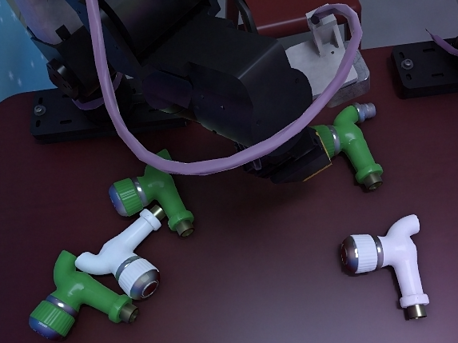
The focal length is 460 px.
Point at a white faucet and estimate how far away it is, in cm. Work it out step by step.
Location: (112, 261)
Edges: (117, 235), (155, 289)
Span in pixels = √((155 − 117)² + (289 − 235)²) = 66 px
Actual span ≈ 7.2 cm
Depth = focal length × actual span / span in pixels = 460 × 7.2 / 66 = 50.2 cm
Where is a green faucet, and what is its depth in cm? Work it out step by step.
Location: (370, 177)
Edges: (334, 120), (371, 190)
Span in pixels = √((371 − 334)² + (190 − 120)²) = 79 px
Actual span ≈ 9.4 cm
Depth = focal length × actual span / span in pixels = 460 × 9.4 / 79 = 54.7 cm
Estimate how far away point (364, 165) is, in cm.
51.1
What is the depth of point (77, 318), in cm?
48.4
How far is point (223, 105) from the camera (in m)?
0.28
